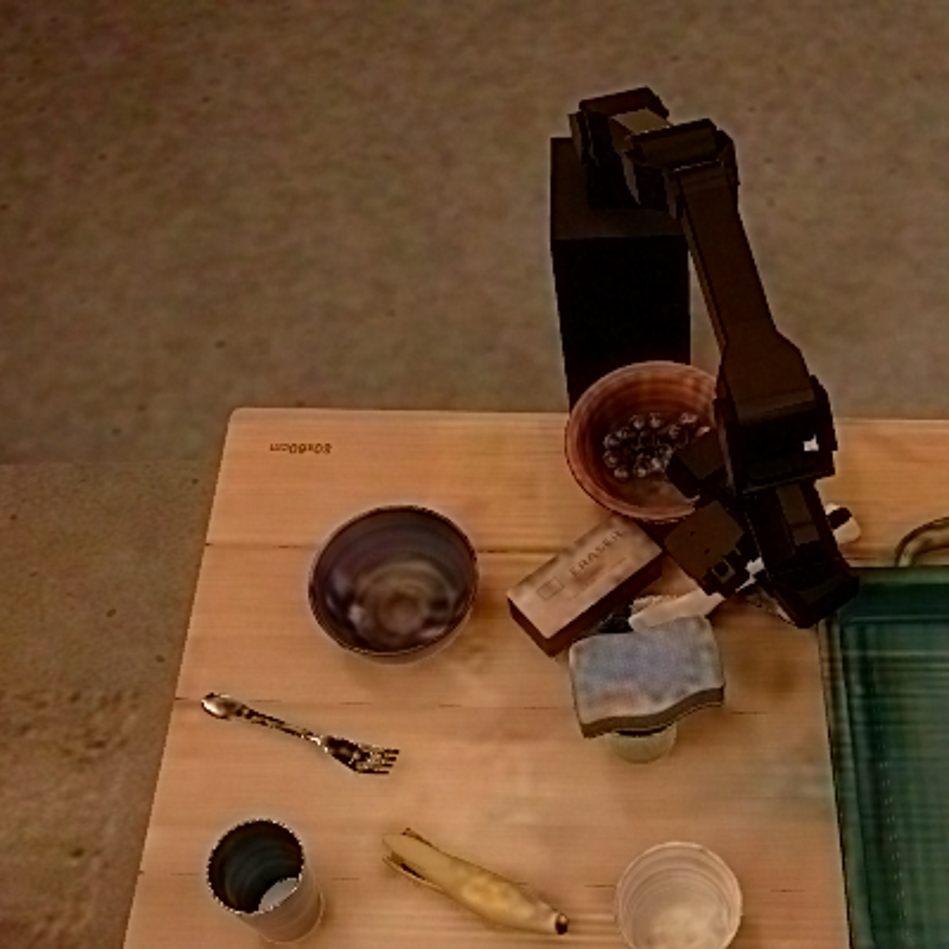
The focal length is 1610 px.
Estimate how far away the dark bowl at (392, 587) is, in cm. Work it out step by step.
Real size ~ 14.0 cm
Edges: (309, 584), (476, 584)
Size in pixels = 476 - 309 = 167 px
Depth = focal length * real size / size in pixels = 1610 * 14.0 / 167 = 135.0 cm
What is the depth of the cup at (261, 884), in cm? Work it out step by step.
Real size ~ 7.5 cm
Edges: (218, 902), (310, 865)
Size in pixels = sqrt((310 - 218)**2 + (902 - 865)**2) = 99 px
Depth = focal length * real size / size in pixels = 1610 * 7.5 / 99 = 122.0 cm
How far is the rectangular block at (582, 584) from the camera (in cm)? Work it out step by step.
Real size ~ 13.2 cm
Edges: (524, 629), (647, 535)
Size in pixels = sqrt((647 - 524)**2 + (629 - 535)**2) = 155 px
Depth = focal length * real size / size in pixels = 1610 * 13.2 / 155 = 137.1 cm
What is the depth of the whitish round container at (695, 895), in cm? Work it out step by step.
Real size ~ 9.5 cm
Edges: (614, 895), (741, 895)
Size in pixels = 741 - 614 = 127 px
Depth = focal length * real size / size in pixels = 1610 * 9.5 / 127 = 120.4 cm
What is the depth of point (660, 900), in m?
1.25
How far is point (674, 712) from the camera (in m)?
1.23
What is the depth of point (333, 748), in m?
1.33
